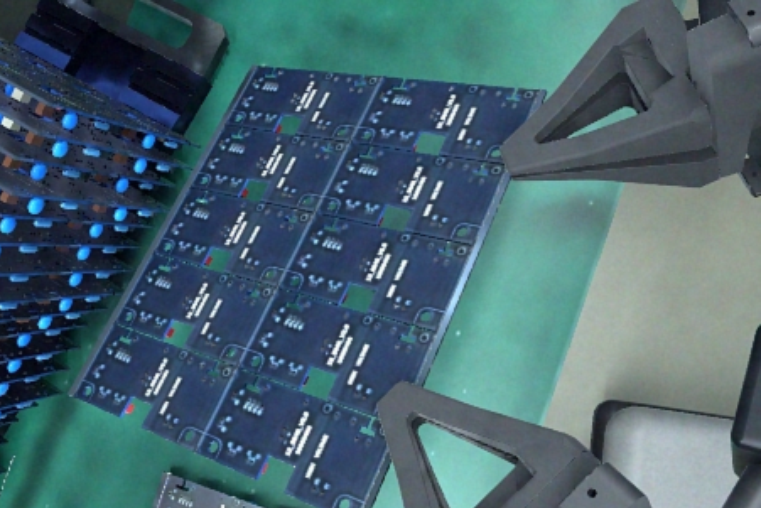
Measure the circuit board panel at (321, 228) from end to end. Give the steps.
True size ≈ 19.8 cm
Endpoints: (215, 460), (391, 77)
Apparent size = sqrt((391 - 215)^2 + (460 - 77)^2) = 422 px
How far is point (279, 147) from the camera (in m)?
0.405
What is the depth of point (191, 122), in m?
0.584
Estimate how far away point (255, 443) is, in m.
0.330
